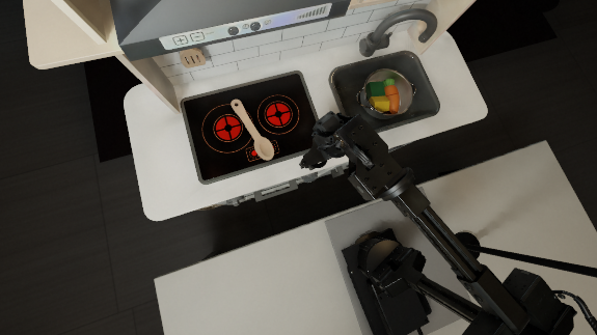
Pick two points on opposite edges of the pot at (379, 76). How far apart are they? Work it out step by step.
Physical size ≈ 12.5 cm
Edges: (372, 116), (401, 73)
Size in pixels = √((401 - 372)² + (116 - 73)²) = 52 px
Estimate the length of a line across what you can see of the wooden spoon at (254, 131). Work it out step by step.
Physical size ≈ 14.9 cm
Edges: (237, 99), (270, 159)
Size in pixels = √((270 - 237)² + (159 - 99)²) = 68 px
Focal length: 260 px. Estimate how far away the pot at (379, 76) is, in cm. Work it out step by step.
Depth = focal length · physical size / size in pixels = 260 · 12.5 / 52 = 62.5 cm
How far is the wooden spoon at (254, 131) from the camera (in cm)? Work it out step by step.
Depth = focal length · physical size / size in pixels = 260 · 14.9 / 68 = 57.0 cm
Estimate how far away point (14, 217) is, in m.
0.96
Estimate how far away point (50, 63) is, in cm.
28.3
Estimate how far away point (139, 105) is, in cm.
54.9
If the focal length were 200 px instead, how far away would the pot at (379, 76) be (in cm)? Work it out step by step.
Depth = focal length · physical size / size in pixels = 200 · 12.5 / 52 = 48.1 cm
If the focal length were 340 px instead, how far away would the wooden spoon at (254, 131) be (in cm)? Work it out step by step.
Depth = focal length · physical size / size in pixels = 340 · 14.9 / 68 = 74.5 cm
